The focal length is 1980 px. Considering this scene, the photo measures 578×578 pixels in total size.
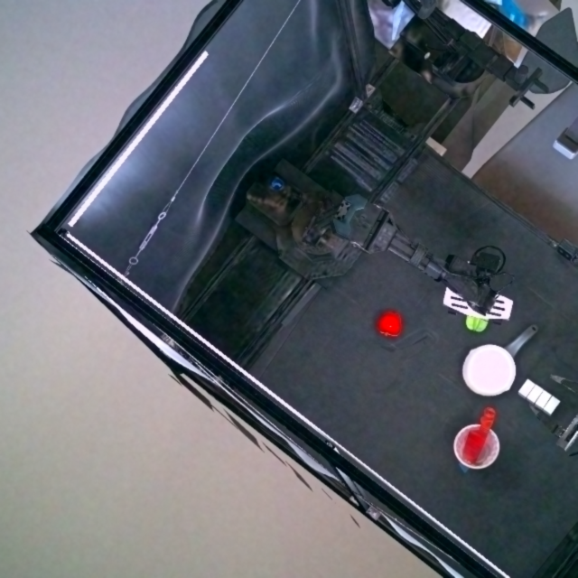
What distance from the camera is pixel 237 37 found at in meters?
3.628

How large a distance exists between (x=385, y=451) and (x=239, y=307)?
47.6cm

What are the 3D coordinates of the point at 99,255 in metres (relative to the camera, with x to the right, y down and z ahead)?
(-0.358, -0.064, 3.743)

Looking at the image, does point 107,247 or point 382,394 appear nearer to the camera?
point 107,247

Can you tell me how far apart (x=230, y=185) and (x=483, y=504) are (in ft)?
3.014

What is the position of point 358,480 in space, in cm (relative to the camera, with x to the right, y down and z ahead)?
(11.2, 31.2, 321.5)

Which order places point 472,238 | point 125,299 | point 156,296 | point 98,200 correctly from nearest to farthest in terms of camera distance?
point 125,299
point 98,200
point 156,296
point 472,238

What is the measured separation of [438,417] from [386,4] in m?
0.943

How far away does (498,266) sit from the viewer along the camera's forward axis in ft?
14.291

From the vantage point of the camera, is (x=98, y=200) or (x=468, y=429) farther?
(x=468, y=429)

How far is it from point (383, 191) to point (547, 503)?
811 millimetres

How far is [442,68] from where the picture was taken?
4.493 metres

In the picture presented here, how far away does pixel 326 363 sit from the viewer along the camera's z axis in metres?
4.561

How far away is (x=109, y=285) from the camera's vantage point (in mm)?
3312

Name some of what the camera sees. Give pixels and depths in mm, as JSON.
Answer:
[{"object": "white round pan", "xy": [496, 362], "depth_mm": 4524}, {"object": "red toy knife", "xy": [473, 452], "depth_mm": 4459}, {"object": "red toy fruit", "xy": [393, 321], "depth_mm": 4513}]

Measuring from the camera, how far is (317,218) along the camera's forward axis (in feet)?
14.411

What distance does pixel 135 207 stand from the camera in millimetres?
3735

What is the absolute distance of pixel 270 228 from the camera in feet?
15.055
